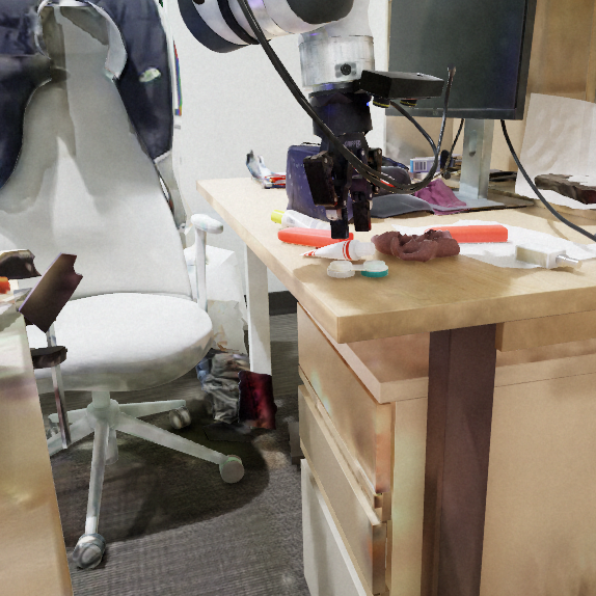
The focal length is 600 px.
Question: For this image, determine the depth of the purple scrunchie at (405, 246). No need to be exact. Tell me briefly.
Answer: Its depth is about 75 cm.

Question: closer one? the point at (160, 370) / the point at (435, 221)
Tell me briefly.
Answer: The point at (435, 221), I think.

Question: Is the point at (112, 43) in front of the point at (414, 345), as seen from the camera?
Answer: no

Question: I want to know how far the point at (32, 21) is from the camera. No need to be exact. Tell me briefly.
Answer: I'd estimate 143 cm.

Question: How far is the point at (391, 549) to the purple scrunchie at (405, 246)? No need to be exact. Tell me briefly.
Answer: roughly 37 cm

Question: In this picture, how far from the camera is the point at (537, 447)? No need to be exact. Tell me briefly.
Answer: 73 cm or so.

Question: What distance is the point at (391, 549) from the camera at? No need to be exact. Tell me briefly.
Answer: Its depth is about 73 cm.

